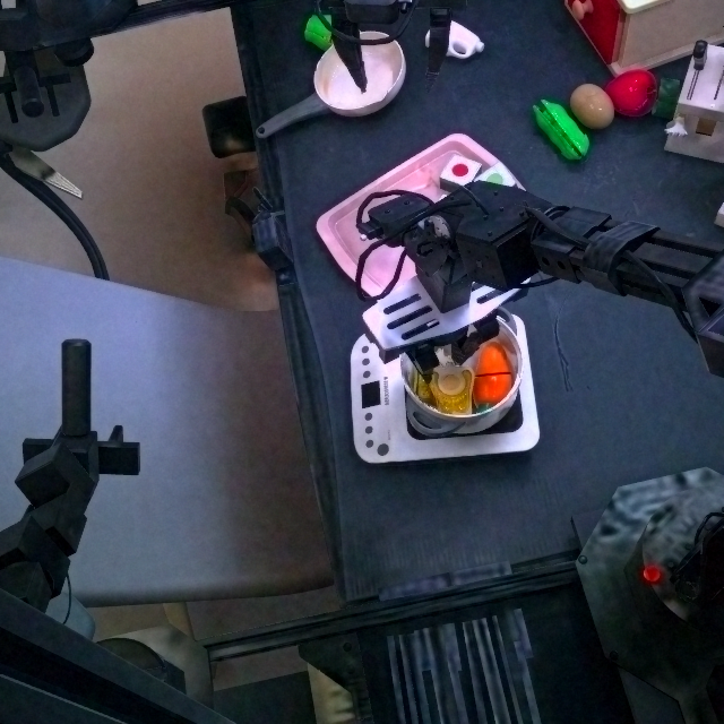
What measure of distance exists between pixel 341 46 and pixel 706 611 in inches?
24.37

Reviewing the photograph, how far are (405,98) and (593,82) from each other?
230 mm

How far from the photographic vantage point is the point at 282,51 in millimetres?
1230

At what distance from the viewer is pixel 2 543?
0.666 meters

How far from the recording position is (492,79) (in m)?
1.169

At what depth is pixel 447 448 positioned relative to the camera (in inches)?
35.96

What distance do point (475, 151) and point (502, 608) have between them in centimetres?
52.9

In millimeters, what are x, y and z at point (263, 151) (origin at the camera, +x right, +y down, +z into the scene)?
(-122, -260, 1157)

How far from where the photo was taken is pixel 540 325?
39.52 inches

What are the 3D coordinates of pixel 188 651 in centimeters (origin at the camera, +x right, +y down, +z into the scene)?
(-15.8, 26.4, 85.8)

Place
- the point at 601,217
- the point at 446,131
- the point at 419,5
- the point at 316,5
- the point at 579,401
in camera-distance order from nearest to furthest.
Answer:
the point at 601,217 < the point at 316,5 < the point at 419,5 < the point at 579,401 < the point at 446,131

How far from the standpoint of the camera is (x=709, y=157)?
3.516 ft

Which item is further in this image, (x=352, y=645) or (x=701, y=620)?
(x=352, y=645)

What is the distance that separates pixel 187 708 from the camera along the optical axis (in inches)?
8.98

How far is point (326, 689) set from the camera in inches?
41.49

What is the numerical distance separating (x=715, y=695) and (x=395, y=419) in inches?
14.71

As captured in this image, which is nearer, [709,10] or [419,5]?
[419,5]

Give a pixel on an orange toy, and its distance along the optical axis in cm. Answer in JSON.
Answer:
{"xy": [500, 364], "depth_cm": 90.7}

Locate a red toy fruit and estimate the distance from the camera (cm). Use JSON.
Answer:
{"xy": [636, 86], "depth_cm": 107.2}
